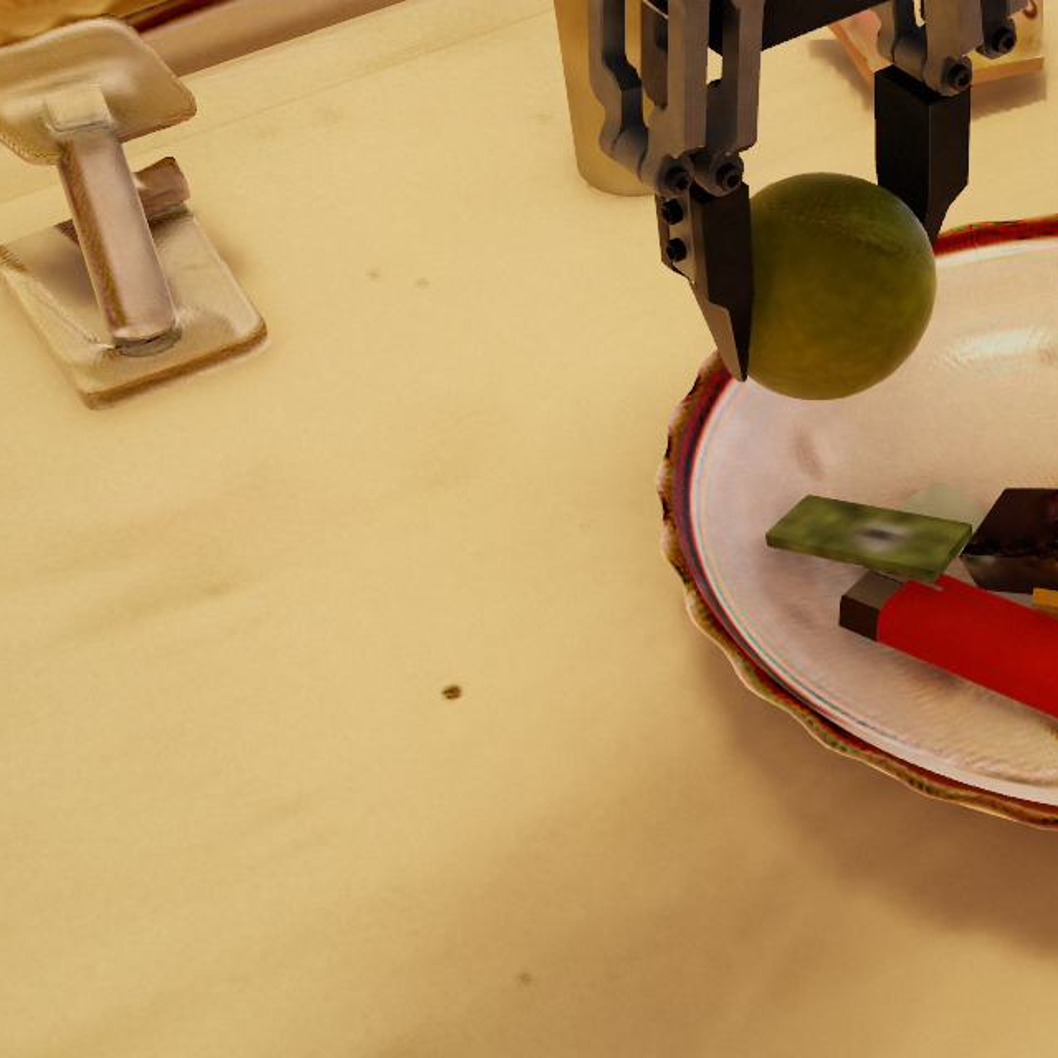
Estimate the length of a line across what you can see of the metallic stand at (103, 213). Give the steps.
Real size: about 12.5 cm
Endpoints: (42, 31), (163, 389)
Size in the image = sqrt((163 - 42)^2 + (389 - 31)^2) = 378 px
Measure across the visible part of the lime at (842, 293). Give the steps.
Real size: about 5.3 cm
Endpoints: (840, 398), (845, 173)
Size in the image = sqrt((845 - 840)^2 + (398 - 173)^2) = 225 px
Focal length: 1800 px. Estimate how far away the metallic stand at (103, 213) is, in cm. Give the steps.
Depth = focal length * real size / size in the image = 1800 * 12.5 / 378 = 59.5 cm
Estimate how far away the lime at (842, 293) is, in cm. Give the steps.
Depth = focal length * real size / size in the image = 1800 * 5.3 / 225 = 42.4 cm
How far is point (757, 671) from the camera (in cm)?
42.1
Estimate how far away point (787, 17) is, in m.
0.366
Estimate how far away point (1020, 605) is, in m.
0.453
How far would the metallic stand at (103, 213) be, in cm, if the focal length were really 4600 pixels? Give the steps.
Depth = focal length * real size / size in the image = 4600 * 12.5 / 378 = 152.1 cm
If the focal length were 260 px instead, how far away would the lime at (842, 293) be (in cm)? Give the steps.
Depth = focal length * real size / size in the image = 260 * 5.3 / 225 = 6.1 cm
